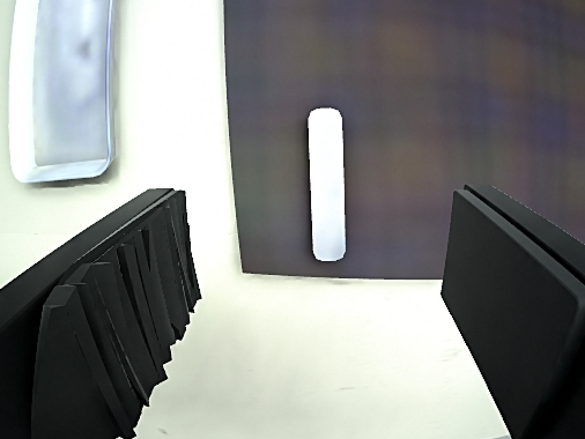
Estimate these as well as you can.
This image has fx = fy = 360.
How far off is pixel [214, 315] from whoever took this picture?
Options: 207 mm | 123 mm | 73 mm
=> 207 mm
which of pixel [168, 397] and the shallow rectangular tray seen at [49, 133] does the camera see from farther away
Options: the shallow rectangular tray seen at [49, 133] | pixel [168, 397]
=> pixel [168, 397]
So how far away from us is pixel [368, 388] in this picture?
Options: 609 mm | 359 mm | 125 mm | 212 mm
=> 212 mm
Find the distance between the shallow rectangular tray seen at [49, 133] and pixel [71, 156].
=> 24 mm
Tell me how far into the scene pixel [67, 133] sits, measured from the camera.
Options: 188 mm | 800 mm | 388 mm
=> 188 mm
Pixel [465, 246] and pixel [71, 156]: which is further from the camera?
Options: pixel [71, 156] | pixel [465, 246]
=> pixel [71, 156]
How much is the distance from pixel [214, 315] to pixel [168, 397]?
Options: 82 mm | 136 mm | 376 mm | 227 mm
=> 82 mm
